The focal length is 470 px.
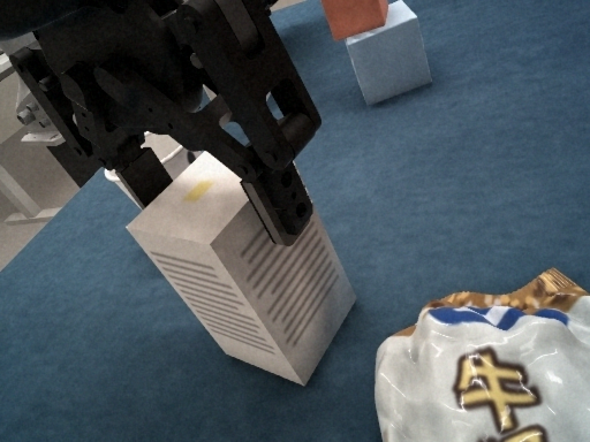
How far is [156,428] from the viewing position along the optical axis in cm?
27.1

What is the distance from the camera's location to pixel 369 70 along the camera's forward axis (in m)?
0.448

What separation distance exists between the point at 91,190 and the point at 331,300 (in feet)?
1.388

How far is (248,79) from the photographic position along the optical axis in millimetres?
145

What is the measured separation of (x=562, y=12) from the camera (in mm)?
466

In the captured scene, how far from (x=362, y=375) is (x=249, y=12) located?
184 millimetres

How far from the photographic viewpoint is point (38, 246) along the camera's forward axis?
1.691 feet

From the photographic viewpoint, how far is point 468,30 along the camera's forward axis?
516mm

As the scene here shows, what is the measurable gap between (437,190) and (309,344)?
153mm

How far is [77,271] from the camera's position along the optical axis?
17.43 inches

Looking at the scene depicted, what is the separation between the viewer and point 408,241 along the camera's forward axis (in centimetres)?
30.8

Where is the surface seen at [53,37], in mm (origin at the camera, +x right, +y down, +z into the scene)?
(-94, -72, 185)

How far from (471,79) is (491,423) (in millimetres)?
357

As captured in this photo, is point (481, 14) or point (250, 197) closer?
point (250, 197)

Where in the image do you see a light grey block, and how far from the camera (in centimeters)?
(400, 43), 43.3 centimeters

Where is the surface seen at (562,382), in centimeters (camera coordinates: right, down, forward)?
(8.4, 5.1, 14.9)

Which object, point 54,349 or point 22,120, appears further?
point 22,120

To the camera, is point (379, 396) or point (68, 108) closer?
point (379, 396)
